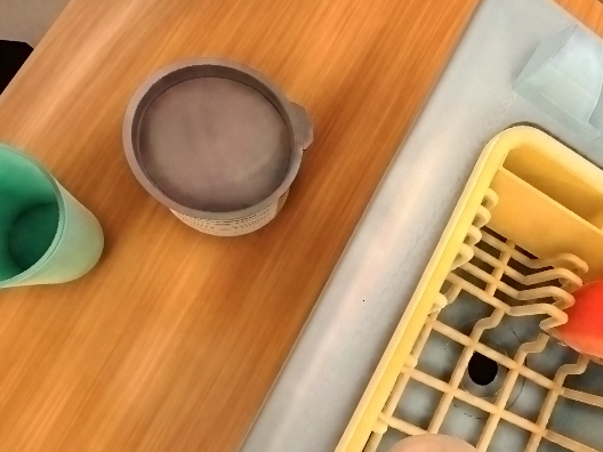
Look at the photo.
In the actual world, the yellow dish rack located at column 533, row 179 is how far from pixel column 252, row 198?
Answer: The estimated distance from pixel column 252, row 198 to the yellow dish rack located at column 533, row 179 is 123 mm.
Find the real distance, not the image one, between pixel column 472, row 19 and pixel column 464, row 187.
Answer: The distance separating pixel column 472, row 19 and pixel column 464, row 187 is roughly 73 mm.
What is the distance between the camera and the yellow dish rack located at column 533, row 179?
Answer: The yellow dish rack located at column 533, row 179 has a depth from the camera of 206 mm.
